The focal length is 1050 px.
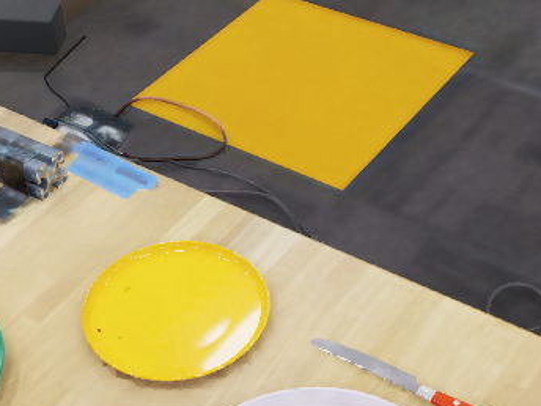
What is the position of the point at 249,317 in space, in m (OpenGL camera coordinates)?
(-0.020, -0.106, -0.980)

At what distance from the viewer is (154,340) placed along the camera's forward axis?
3.158 ft

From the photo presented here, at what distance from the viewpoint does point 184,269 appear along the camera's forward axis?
3.380ft

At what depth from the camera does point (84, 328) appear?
0.97 m

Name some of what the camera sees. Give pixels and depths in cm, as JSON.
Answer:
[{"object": "yellow plate", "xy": [153, 321], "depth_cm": 98.0}]

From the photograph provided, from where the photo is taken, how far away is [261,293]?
1.00m

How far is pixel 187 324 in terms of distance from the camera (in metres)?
0.97

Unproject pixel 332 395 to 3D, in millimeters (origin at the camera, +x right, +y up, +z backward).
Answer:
(52, -164, -895)

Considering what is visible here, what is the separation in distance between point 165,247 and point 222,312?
0.345 feet

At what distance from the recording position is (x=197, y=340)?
96.1 centimetres

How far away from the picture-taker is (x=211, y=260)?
3.408ft

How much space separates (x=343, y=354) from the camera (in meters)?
0.95
